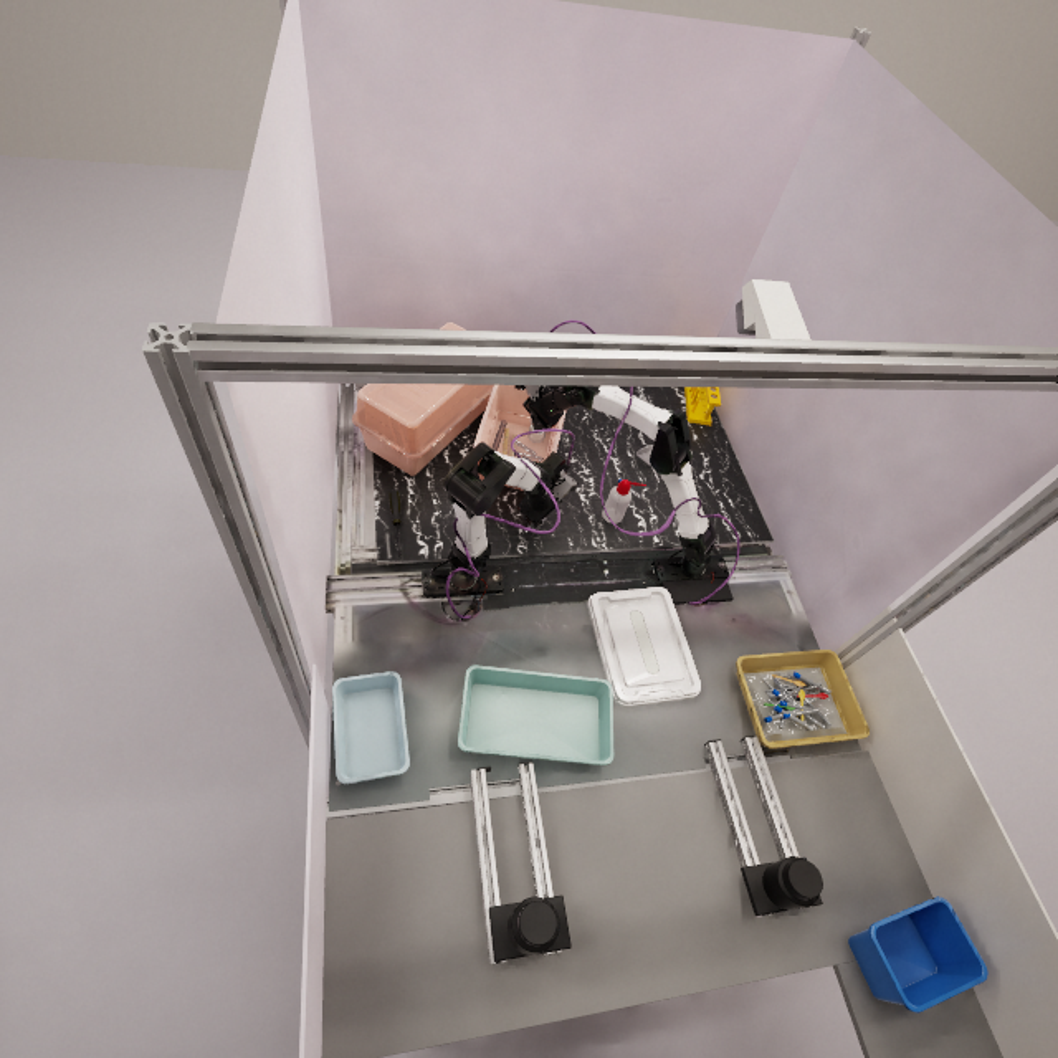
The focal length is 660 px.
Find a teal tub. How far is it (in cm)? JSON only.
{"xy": [526, 718], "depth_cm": 146.7}
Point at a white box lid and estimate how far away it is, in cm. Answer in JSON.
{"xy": [647, 647], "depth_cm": 159.4}
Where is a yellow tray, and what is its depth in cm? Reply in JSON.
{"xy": [862, 731], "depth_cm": 151.9}
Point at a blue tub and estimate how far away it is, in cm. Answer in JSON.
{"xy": [931, 944], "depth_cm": 130.0}
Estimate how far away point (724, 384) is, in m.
0.739
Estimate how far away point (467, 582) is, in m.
1.586
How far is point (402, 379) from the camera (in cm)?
66.8
